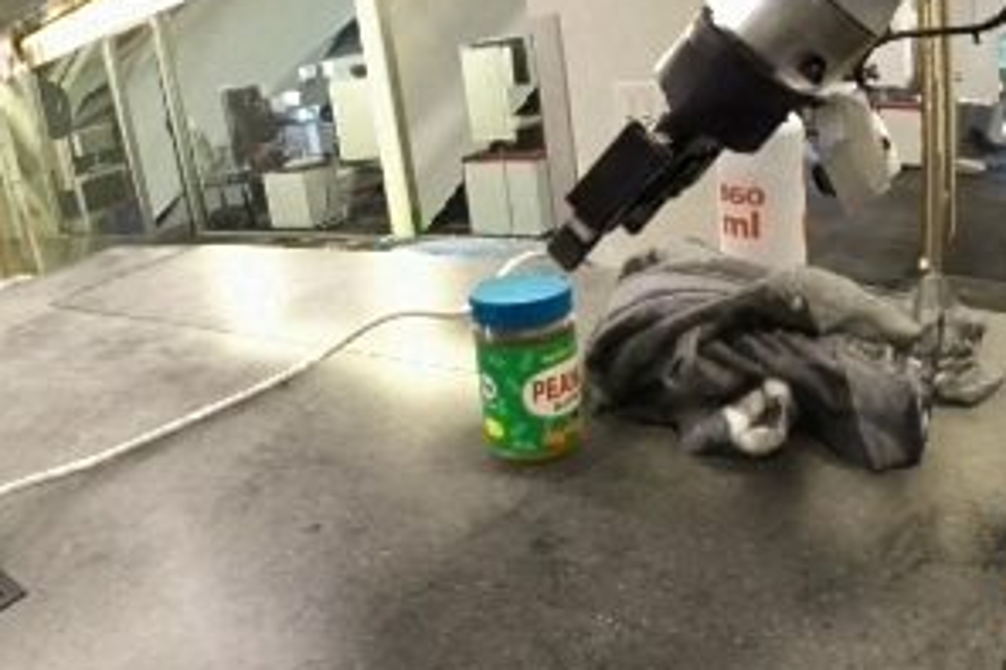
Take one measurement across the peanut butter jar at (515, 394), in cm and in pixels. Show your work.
Physical size ~ 7.2 cm
Opposite edges: (479, 398), (581, 388)
Apparent size = sqrt((581 - 479)**2 + (398 - 388)**2) = 102 px
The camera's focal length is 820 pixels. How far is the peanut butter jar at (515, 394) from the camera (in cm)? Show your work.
Distance = focal length * physical size / apparent size = 820 * 7.2 / 102 = 57.9 cm
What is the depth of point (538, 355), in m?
0.547
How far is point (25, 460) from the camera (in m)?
0.742
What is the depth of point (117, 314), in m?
1.212
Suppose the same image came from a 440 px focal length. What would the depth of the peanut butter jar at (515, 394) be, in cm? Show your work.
Distance = focal length * physical size / apparent size = 440 * 7.2 / 102 = 31.1 cm
